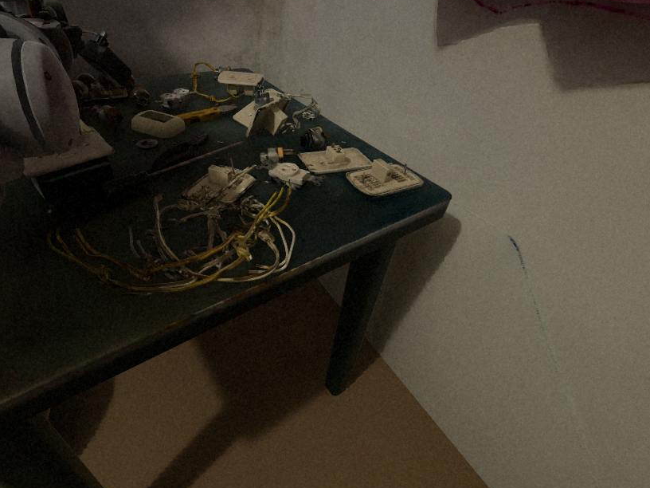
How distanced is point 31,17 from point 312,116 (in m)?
0.489

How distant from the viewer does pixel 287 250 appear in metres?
0.425

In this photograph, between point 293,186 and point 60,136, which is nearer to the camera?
point 60,136

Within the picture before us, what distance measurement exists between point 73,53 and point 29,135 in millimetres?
200

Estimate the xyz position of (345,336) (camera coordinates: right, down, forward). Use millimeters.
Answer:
(46, 218, 839)

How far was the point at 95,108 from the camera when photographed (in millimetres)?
656

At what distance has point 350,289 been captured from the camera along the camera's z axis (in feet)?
2.470

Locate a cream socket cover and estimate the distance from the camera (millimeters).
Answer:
(146, 123), 630 millimeters

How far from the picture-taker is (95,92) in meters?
0.722

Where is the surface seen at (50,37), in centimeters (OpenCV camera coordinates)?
(-25.6, -19.2, 30.3)

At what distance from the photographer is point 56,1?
1.141ft

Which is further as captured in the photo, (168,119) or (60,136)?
(168,119)

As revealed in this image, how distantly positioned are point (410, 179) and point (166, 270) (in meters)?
0.427

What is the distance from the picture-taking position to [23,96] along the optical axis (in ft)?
0.663

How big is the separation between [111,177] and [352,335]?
591mm

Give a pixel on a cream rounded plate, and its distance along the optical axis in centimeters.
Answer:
[394, 179], 60.1 centimeters

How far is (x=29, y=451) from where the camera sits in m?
0.368

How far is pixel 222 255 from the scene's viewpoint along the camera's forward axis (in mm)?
394

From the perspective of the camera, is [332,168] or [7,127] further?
[332,168]
